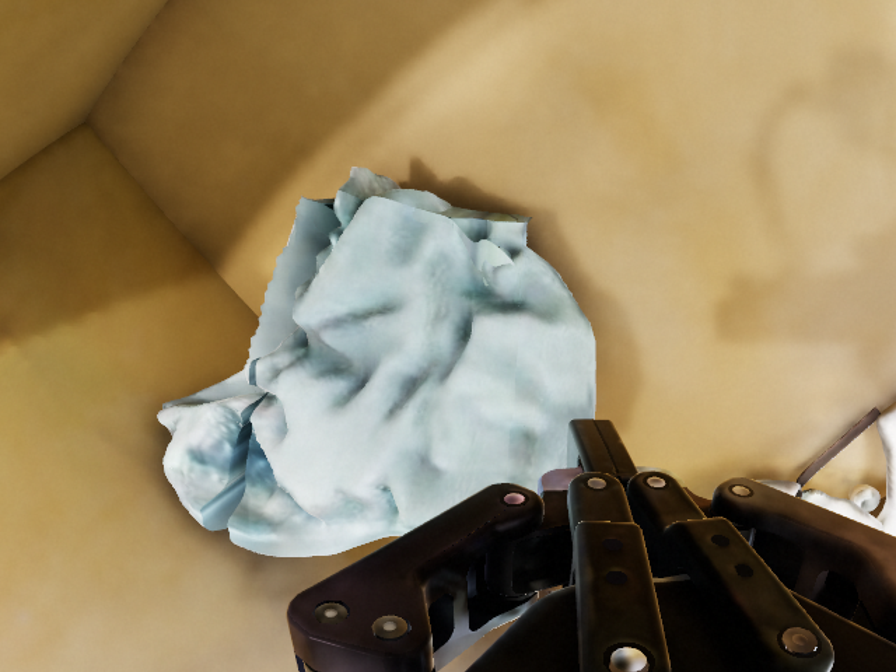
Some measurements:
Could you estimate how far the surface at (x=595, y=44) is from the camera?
19.4 cm.
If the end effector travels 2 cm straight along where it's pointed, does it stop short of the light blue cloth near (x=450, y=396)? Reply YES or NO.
YES.
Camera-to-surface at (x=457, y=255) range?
21.6 cm.
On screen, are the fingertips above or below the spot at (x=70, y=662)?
Above.
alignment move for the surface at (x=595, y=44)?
1.2 cm to the right and 12.9 cm up.
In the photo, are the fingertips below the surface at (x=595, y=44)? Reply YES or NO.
YES.
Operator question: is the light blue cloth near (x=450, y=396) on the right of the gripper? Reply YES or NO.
NO.
